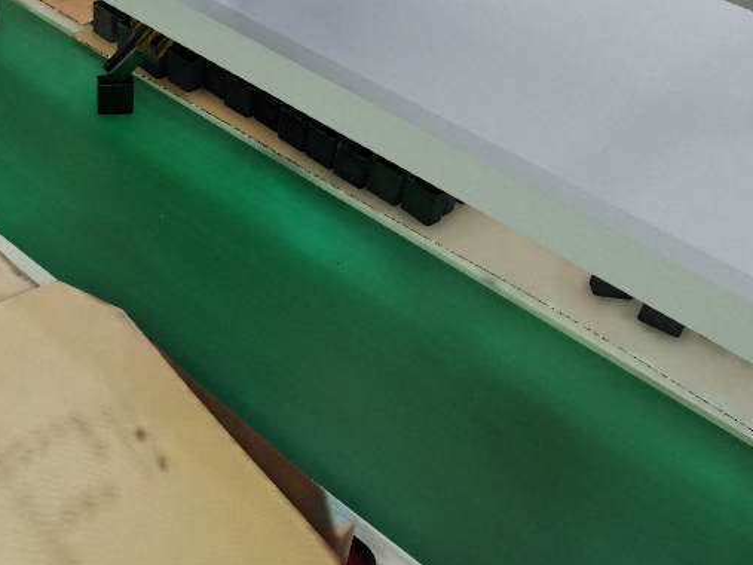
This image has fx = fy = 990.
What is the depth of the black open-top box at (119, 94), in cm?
144.5
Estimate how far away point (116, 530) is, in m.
0.80
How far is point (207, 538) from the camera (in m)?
0.81
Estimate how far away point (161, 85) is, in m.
1.55
